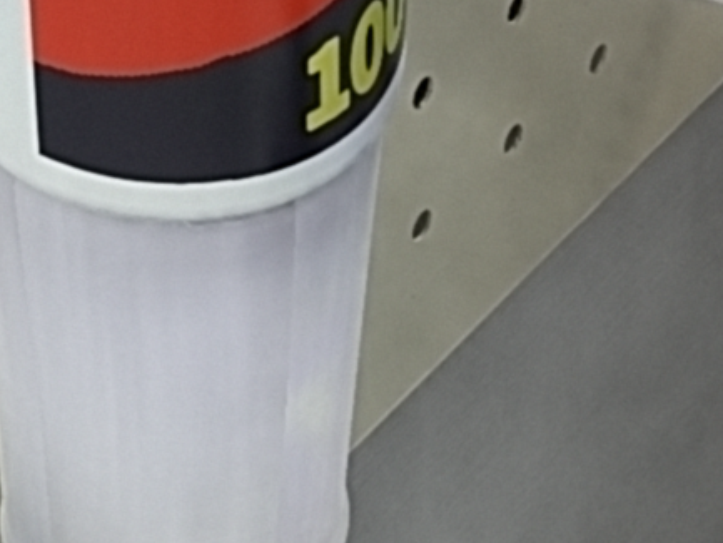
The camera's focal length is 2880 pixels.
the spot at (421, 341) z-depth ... 0.52 m
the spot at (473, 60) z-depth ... 0.50 m
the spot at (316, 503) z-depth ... 0.23 m
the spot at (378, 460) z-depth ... 0.61 m
